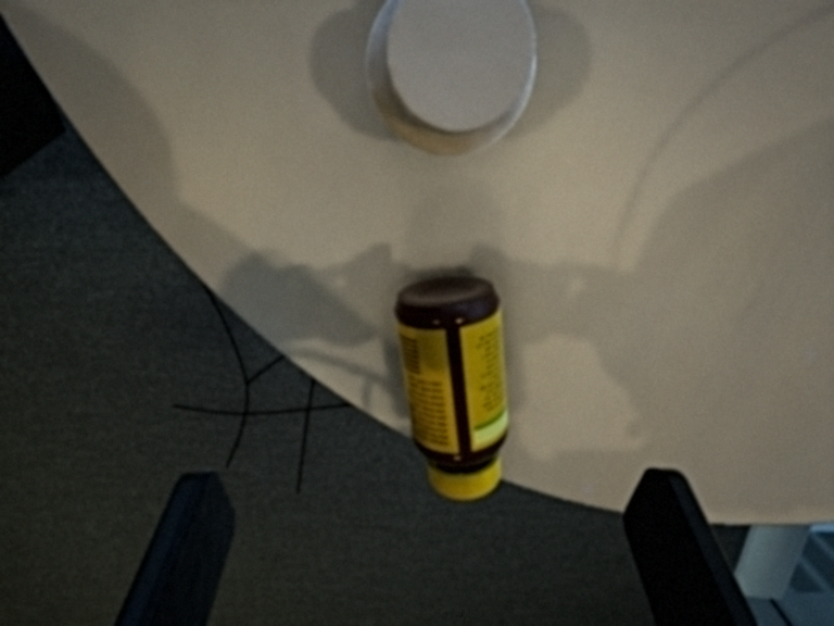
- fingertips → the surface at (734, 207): 21.4cm
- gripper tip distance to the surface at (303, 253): 15.5cm
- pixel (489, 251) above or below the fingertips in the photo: Above
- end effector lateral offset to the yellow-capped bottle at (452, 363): 1.3cm to the right
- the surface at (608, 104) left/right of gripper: Right
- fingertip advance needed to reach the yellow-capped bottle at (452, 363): 8.1cm
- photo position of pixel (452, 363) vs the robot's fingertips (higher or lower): Higher
